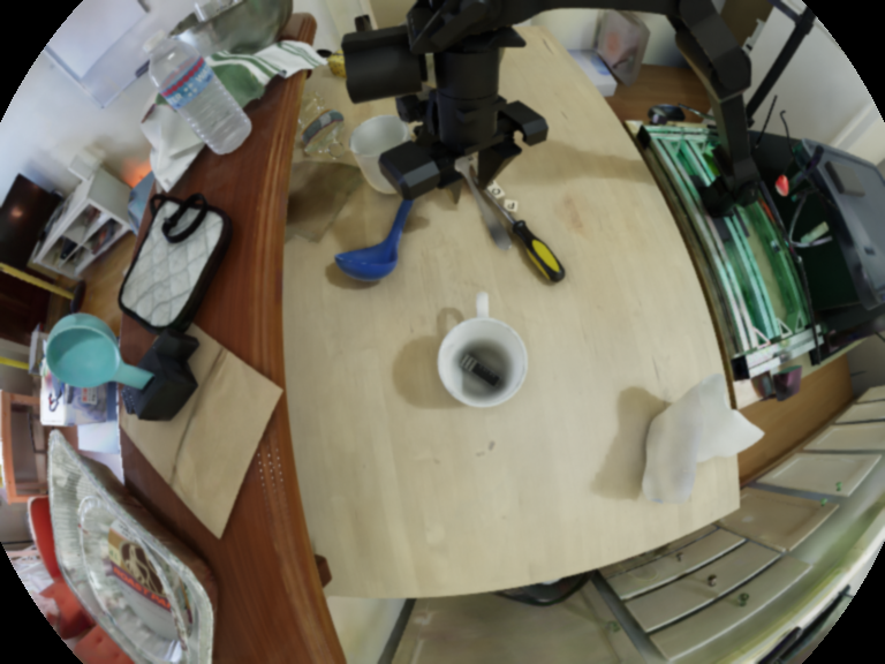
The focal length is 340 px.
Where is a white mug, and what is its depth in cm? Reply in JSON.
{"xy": [501, 339], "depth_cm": 35.4}
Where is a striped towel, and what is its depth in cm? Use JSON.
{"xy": [285, 62], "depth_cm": 37.5}
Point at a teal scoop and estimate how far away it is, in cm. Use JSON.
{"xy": [95, 361], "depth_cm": 18.6}
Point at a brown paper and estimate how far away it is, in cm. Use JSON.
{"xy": [217, 457], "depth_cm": 24.7}
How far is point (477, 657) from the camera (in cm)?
54.3
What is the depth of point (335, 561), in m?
0.361
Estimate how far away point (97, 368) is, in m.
0.186
